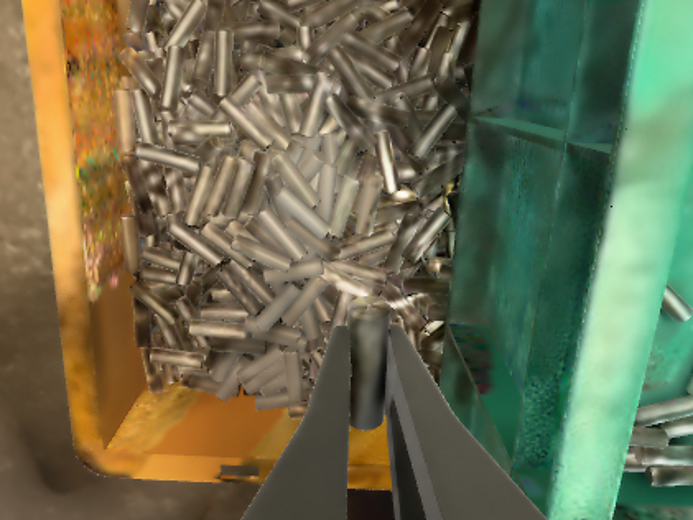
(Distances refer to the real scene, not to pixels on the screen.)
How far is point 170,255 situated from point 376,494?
0.325m

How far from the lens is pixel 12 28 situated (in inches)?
16.48

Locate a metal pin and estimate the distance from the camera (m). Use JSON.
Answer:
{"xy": [358, 135], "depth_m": 0.300}

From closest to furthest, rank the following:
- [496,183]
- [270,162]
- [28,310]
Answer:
[496,183]
[270,162]
[28,310]

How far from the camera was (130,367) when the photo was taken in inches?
13.81

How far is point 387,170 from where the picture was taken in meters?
0.314

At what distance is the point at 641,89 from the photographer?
0.395ft

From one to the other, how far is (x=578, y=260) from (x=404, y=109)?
16.7 cm

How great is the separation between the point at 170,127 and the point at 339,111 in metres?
0.089

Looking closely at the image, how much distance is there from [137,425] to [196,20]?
233 mm

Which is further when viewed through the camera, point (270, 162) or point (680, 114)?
point (270, 162)

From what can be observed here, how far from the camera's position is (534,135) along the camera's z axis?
17.8cm

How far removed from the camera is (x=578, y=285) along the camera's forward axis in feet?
0.539

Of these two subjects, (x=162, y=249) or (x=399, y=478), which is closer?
(x=399, y=478)

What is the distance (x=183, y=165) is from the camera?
30.2cm

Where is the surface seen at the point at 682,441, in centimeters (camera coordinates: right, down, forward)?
(17.9, 9.7, 31.6)

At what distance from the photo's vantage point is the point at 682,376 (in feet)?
0.998

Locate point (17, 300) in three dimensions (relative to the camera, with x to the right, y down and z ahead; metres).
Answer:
(-0.277, 0.034, 0.480)
